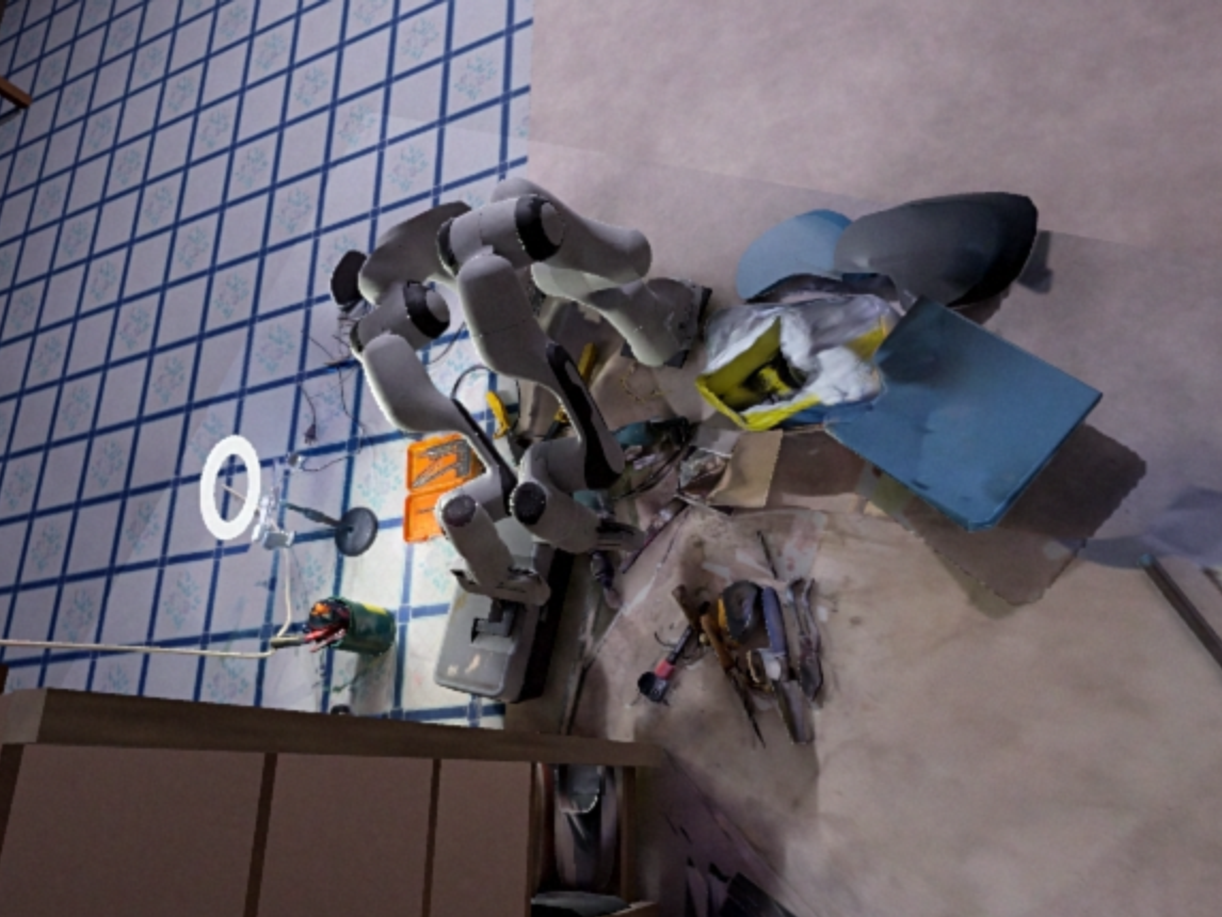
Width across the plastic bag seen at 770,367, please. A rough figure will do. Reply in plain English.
About 0.4 m.

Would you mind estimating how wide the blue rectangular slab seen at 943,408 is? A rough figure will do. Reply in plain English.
The blue rectangular slab seen at 943,408: about 0.4 m.

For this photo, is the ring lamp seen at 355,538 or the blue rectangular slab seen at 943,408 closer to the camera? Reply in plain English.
Going with the blue rectangular slab.

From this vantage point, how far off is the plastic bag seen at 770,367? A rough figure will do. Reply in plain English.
Roughly 1.8 m from the viewpoint.

